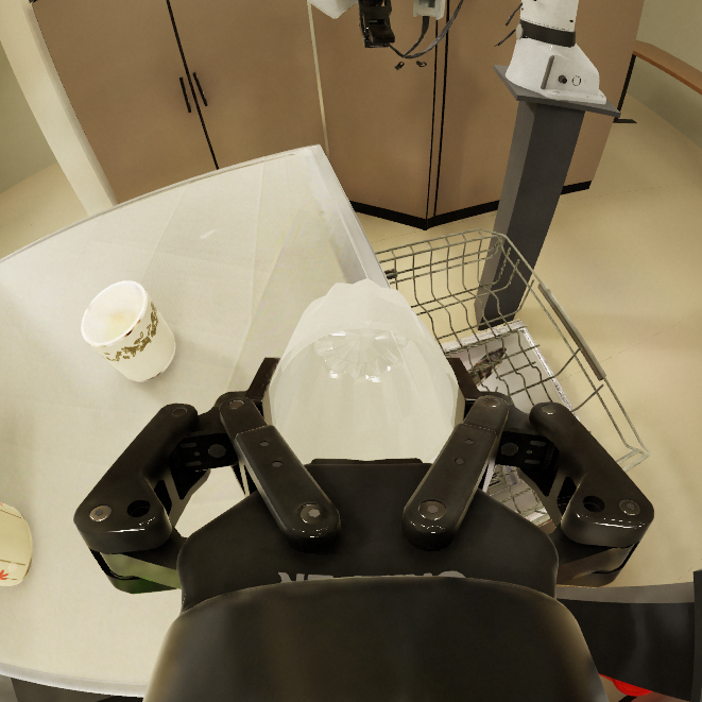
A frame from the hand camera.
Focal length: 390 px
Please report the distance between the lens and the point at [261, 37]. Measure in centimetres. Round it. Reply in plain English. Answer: That's 96 cm.
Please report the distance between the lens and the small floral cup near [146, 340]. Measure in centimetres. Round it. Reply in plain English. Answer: That's 28 cm.
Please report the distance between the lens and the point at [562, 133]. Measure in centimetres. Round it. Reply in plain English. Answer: That's 65 cm.
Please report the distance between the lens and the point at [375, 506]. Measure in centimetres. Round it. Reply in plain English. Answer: That's 9 cm.
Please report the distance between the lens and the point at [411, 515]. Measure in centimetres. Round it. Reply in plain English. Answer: That's 7 cm.
